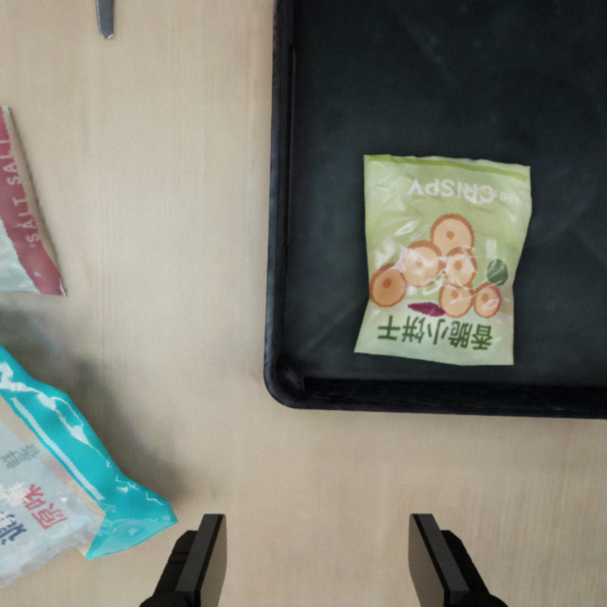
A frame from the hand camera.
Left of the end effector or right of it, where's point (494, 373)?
Right.
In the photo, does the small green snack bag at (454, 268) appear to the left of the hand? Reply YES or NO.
NO.
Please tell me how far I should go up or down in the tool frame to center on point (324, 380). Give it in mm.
17 millimeters up.
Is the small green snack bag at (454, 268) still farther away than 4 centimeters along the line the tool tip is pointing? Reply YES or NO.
YES.
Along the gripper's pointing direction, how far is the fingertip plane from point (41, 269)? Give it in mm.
About 123 millimeters.
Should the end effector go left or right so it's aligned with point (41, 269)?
Left.
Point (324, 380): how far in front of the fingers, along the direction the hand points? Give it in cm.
About 13 centimeters.
